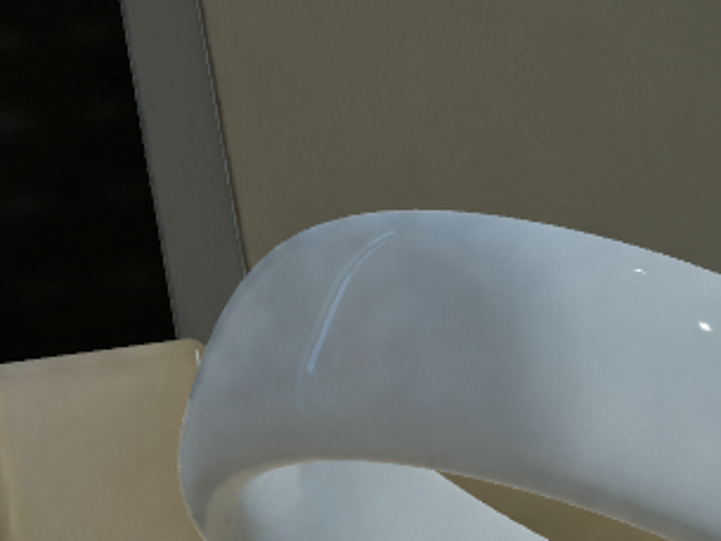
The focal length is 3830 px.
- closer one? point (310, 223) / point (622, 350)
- point (622, 350)
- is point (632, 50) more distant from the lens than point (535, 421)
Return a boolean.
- true
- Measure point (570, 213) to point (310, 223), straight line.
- 0.025 m
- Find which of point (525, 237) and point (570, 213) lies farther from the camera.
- point (570, 213)
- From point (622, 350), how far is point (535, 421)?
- 0.006 m
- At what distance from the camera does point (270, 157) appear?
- 0.359 m
